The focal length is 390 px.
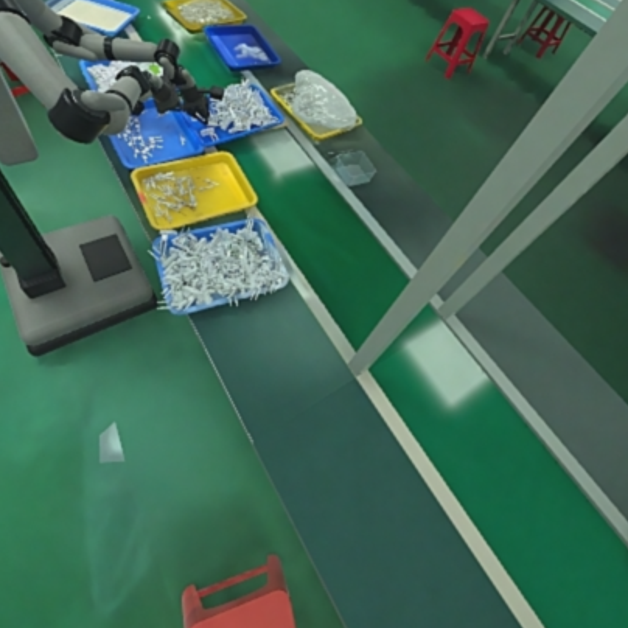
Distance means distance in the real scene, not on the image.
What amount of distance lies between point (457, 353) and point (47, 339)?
1.454 metres

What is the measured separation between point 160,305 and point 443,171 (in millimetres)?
2045

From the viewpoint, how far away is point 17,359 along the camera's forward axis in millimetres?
1600

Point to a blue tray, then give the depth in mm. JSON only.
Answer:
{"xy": [170, 143], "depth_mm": 1273}

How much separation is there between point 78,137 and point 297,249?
25.59 inches

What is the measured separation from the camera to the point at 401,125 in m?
2.764

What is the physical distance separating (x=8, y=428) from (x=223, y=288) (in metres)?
1.100

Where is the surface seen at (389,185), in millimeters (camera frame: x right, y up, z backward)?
(288, 491, -1388)

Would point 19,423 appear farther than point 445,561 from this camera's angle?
Yes

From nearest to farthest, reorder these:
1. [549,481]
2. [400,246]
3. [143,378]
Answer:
[549,481] → [400,246] → [143,378]

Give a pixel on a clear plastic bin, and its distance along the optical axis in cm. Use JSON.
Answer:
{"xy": [361, 170], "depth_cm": 139.6}

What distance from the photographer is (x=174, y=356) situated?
67.65 inches

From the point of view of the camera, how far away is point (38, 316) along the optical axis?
1.483 meters

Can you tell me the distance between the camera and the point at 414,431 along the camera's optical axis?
1022 millimetres

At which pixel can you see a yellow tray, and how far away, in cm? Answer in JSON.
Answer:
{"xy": [221, 204], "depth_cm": 120.0}

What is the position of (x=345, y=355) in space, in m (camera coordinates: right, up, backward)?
(0.090, -0.094, -1.059)

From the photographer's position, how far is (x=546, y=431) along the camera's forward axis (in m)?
1.075

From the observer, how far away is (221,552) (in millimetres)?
1471

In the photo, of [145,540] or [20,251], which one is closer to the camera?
[20,251]

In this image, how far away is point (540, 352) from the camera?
3.885 ft
